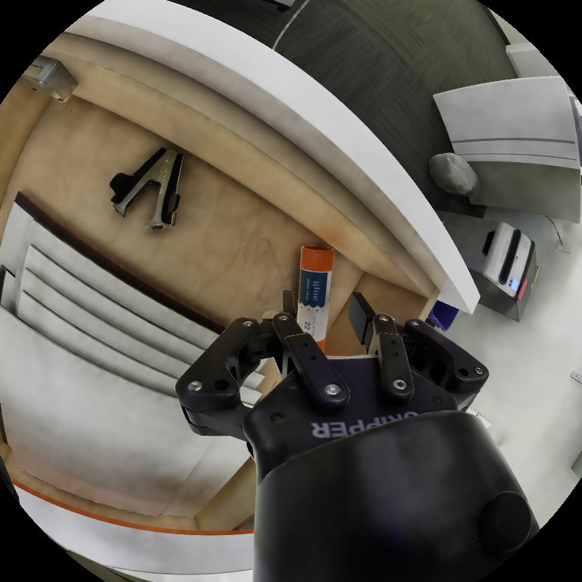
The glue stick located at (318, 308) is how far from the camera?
around 7.5in

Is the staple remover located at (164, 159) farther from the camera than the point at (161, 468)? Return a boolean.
false

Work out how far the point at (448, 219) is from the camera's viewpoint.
around 41.4in

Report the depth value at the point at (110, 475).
around 6.2in

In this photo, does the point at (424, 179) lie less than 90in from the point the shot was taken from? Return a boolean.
true

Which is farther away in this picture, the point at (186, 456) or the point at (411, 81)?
the point at (411, 81)

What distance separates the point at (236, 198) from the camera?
around 6.5in

